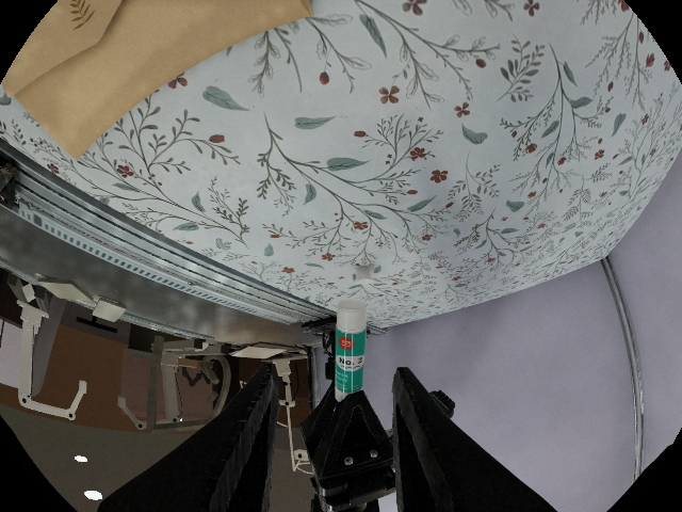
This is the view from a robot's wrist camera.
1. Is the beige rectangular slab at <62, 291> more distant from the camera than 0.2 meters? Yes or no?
Yes
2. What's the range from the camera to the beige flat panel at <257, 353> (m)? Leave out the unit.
0.910
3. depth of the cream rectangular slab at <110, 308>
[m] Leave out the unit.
0.442
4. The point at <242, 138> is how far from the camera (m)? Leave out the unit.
0.161
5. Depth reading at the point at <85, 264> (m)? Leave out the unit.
0.279
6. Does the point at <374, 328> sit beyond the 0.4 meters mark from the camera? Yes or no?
Yes
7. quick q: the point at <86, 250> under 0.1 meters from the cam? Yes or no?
No
